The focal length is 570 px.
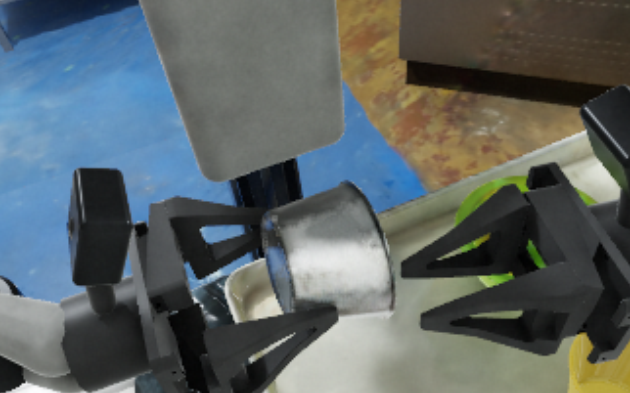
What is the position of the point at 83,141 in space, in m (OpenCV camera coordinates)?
(-0.851, -0.201, 2.035)

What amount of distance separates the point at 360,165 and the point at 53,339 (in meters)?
1.562

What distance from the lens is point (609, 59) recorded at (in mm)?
1700

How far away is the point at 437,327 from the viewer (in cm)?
31.7

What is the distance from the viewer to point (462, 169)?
1.758 m

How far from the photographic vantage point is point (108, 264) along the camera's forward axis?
25.3cm

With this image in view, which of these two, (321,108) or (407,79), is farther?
(407,79)

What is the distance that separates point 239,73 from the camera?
52.1cm

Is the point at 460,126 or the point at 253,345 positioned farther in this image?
the point at 460,126

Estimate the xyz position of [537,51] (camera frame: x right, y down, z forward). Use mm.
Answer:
(665, -435, 1759)

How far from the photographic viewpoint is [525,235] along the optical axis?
13.47 inches

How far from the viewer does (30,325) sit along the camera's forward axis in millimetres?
293

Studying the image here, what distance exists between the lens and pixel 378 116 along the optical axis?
1.961 meters

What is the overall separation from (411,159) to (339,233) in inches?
60.25

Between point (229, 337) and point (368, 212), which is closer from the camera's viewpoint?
point (229, 337)

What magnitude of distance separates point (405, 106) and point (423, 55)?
17.8 cm

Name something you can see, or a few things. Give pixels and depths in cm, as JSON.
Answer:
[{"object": "steel mug", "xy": [302, 255], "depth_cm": 30.7}]

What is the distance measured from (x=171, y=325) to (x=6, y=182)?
73.78 inches
